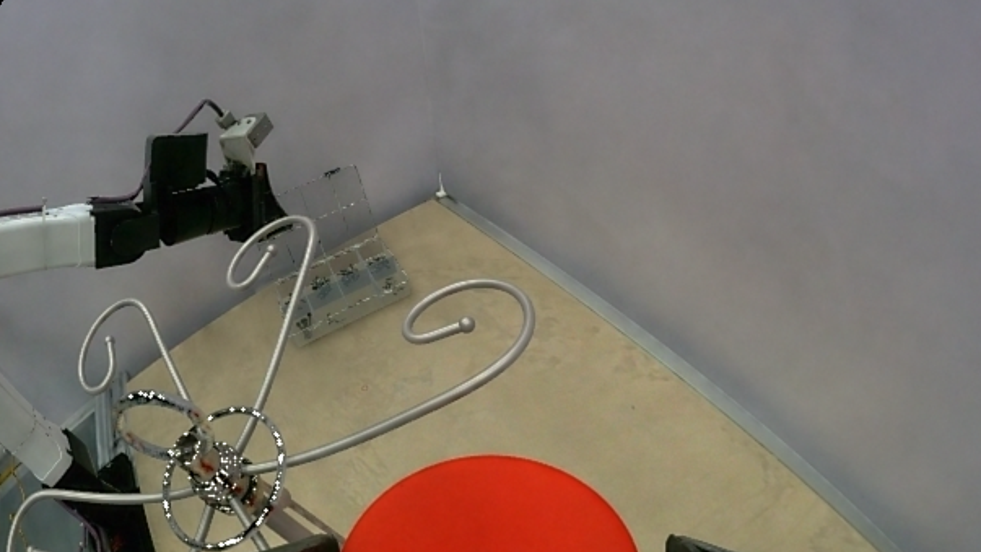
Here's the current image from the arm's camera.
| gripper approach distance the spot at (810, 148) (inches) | 10 |
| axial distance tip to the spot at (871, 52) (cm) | 20 |
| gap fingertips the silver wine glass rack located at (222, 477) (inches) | 4 |
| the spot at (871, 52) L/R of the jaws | right |
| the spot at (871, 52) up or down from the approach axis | up |
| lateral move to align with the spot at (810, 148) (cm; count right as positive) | 27 |
